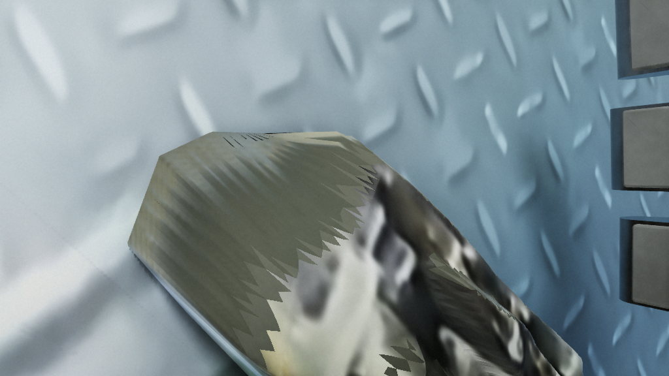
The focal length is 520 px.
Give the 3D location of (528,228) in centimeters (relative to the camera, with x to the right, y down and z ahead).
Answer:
(8.7, 1.8, 23.3)

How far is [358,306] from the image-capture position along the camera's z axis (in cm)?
13.4

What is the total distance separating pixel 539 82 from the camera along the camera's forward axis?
25.1 cm

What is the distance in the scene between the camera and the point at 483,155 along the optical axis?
22.2 cm

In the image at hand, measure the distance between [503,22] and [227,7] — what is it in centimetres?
13.8

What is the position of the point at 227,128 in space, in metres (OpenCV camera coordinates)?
(-0.032, -0.018, 0.157)

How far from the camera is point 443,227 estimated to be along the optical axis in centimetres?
15.5

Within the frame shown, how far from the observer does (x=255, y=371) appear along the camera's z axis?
131 millimetres

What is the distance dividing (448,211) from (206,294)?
4.32 inches

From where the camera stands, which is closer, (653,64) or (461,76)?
(653,64)

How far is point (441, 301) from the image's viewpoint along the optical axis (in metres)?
0.149

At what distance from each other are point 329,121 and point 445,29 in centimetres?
7.6

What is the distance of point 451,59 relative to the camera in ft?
0.715

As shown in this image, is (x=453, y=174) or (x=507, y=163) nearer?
(x=453, y=174)

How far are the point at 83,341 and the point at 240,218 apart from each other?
0.049 m

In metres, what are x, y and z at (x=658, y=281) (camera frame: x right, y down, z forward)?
(0.104, 0.030, 0.167)

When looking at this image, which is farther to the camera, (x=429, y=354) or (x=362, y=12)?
(x=362, y=12)

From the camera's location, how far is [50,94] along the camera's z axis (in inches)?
5.18

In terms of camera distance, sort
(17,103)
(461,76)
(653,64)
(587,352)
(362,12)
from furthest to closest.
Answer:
(587,352) → (461,76) → (362,12) → (653,64) → (17,103)

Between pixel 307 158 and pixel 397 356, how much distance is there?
60 mm

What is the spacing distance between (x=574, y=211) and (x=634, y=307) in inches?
2.70

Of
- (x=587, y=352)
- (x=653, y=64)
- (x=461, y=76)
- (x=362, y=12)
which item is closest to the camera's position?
(x=653, y=64)

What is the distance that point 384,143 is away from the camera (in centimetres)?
19.2
